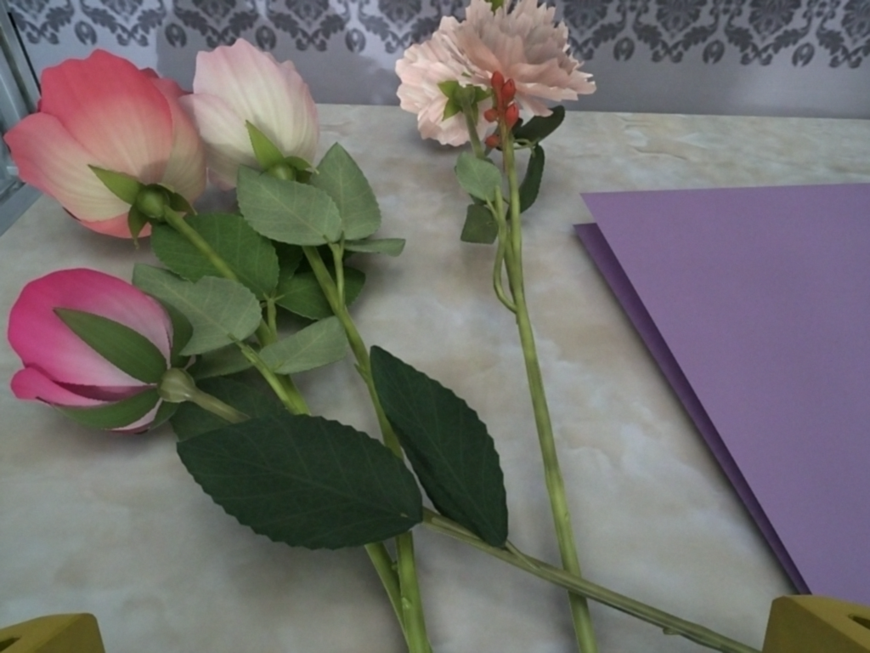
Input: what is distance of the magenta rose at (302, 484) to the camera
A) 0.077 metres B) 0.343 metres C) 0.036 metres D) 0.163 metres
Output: D) 0.163 metres
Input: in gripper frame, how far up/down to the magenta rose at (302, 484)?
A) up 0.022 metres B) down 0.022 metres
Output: B) down 0.022 metres
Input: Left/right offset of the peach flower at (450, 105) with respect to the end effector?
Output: right 0.012 metres
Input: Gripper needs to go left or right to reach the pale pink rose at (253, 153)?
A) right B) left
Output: B) left
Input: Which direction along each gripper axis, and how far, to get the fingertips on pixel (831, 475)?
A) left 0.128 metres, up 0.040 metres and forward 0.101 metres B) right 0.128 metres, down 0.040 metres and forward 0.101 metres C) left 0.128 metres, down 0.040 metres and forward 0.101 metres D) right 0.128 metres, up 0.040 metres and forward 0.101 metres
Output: B) right 0.128 metres, down 0.040 metres and forward 0.101 metres
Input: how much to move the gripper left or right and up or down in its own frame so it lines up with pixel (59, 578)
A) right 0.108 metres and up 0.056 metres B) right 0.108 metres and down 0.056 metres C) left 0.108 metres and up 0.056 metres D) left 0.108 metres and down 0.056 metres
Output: D) left 0.108 metres and down 0.056 metres
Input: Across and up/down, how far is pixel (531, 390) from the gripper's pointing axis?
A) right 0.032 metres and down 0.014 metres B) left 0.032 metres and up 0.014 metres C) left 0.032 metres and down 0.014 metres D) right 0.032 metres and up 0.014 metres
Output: A) right 0.032 metres and down 0.014 metres
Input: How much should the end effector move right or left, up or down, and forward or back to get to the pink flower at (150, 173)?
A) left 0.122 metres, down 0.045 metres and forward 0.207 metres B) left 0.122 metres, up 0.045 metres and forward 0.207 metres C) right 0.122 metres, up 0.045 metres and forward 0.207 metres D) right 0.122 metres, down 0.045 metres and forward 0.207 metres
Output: B) left 0.122 metres, up 0.045 metres and forward 0.207 metres
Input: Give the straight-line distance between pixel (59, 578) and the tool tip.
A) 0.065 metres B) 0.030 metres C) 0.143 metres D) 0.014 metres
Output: C) 0.143 metres
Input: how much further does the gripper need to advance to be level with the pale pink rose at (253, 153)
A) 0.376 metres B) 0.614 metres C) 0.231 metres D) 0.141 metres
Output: C) 0.231 metres
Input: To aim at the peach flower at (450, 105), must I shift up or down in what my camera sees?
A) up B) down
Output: A) up
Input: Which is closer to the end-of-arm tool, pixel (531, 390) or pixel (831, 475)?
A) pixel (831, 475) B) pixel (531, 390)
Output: B) pixel (531, 390)
